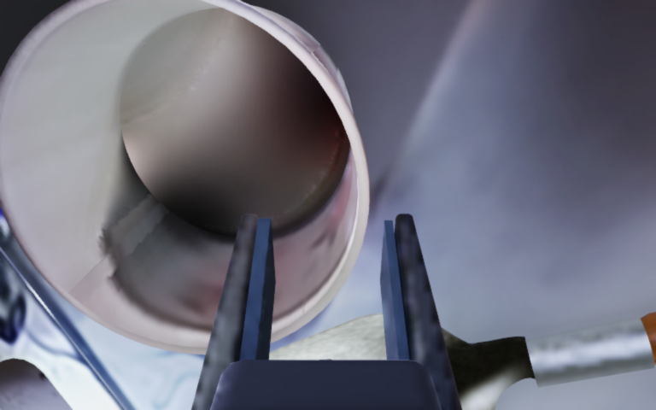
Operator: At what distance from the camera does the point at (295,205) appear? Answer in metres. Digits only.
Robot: 0.251
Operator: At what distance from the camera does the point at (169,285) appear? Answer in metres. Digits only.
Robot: 0.231
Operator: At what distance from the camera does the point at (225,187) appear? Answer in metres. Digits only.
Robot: 0.252
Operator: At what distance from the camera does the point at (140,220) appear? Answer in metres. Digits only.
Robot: 0.247
